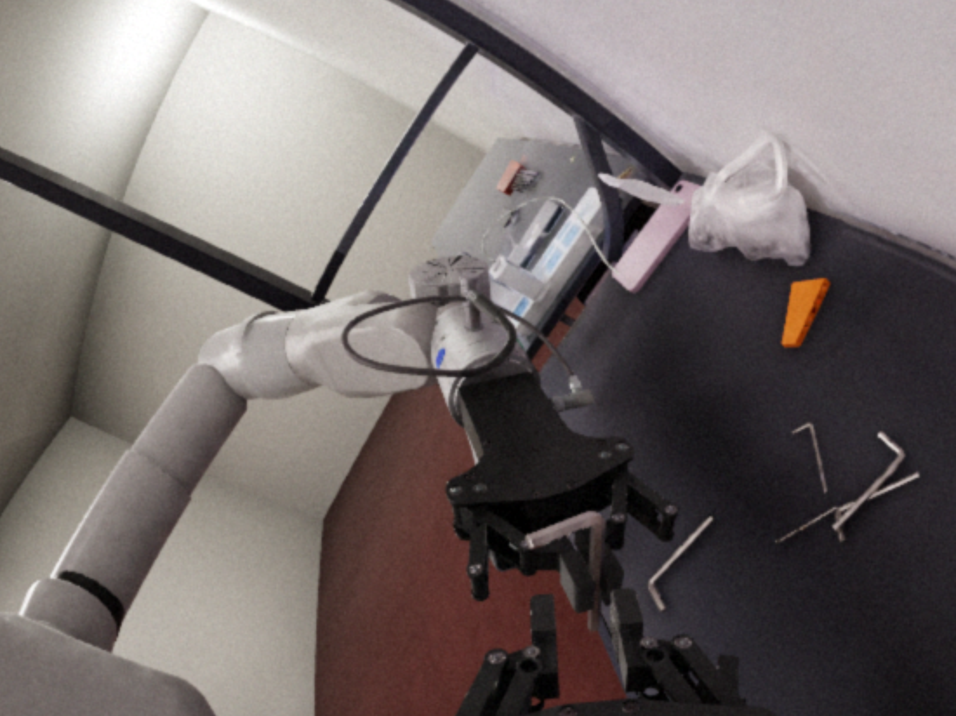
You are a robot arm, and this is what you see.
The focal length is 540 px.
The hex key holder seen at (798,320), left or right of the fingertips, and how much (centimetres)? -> Right: 19.4 centimetres
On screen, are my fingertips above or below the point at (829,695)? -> Above
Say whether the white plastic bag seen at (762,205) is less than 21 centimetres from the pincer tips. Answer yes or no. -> No
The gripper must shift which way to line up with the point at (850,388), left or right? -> Right
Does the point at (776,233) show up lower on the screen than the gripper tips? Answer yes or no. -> No
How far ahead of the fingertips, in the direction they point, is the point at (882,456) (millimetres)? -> 125 millimetres
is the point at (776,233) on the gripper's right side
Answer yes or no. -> Yes
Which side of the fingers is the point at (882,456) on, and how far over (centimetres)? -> Right: 20.8 centimetres
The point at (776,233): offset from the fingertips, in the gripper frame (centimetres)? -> Right: 19.1 centimetres / up: 12.9 centimetres / forward: 29.0 centimetres
